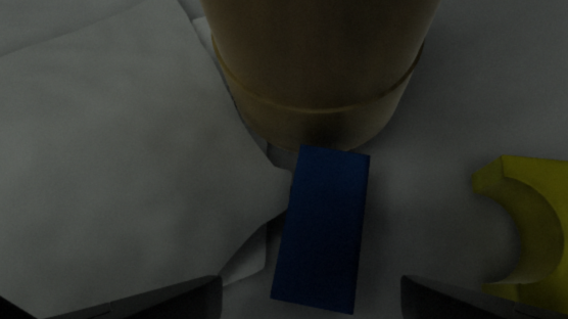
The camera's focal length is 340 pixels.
**How far into the scene is the blue block at (x=321, y=257), counting from the camera?**
124 mm.

**The point at (x=36, y=88): nearer than 300 mm to the end effector's fingertips?**
Yes.

**Would the tool's pointing direction hit within 40 mm of the point at (x=202, y=133)?**
No.

**How far left or right of the fingertips is the blue block at (x=321, y=257)?**
4 mm to the right.

**How far forward is the point at (x=202, y=133), measured from the fingertips along where the gripper points?**
52 mm.

